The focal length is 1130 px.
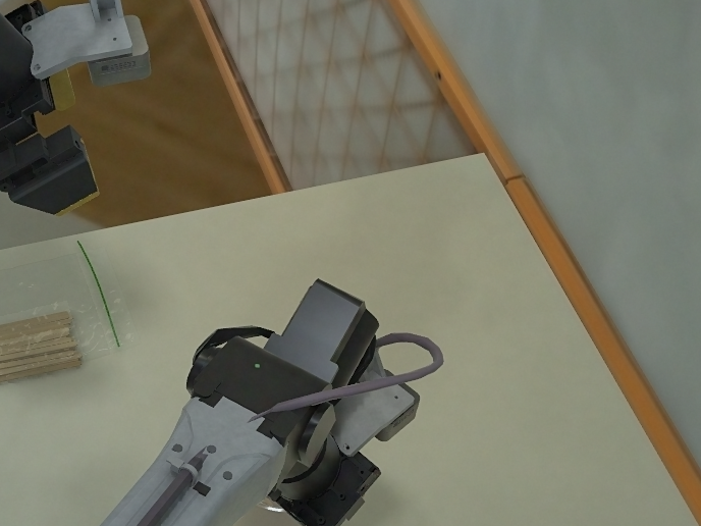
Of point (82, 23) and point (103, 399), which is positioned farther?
point (103, 399)

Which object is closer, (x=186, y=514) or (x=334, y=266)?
(x=186, y=514)

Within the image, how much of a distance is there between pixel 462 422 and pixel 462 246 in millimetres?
223

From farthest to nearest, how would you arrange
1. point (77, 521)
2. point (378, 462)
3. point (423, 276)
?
point (423, 276) > point (378, 462) > point (77, 521)

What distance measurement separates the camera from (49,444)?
1042 millimetres

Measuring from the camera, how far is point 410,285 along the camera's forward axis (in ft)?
3.949

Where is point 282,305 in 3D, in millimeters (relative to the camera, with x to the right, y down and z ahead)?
(-70, 44, 1169)

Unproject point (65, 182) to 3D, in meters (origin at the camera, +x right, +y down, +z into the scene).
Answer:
(-0.194, -0.054, 0.771)

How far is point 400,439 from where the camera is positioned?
1088mm

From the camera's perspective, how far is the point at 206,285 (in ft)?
3.850

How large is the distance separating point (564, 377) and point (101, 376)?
0.463 meters

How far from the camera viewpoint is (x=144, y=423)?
1067mm

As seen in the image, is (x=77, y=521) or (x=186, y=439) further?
(x=77, y=521)

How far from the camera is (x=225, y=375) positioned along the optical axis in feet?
2.194

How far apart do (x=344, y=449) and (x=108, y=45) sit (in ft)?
1.088

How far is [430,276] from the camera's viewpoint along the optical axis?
1.214 metres

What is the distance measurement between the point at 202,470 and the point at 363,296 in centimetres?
58.7

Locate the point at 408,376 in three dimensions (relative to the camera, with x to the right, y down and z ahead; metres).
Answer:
(0.035, 0.070, 0.696)

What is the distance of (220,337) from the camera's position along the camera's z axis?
71.8 cm

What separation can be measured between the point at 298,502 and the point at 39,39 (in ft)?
1.224

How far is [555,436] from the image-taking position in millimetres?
1110

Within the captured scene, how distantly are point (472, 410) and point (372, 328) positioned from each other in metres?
0.366

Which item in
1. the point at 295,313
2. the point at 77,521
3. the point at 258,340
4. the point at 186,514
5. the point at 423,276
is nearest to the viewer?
the point at 186,514
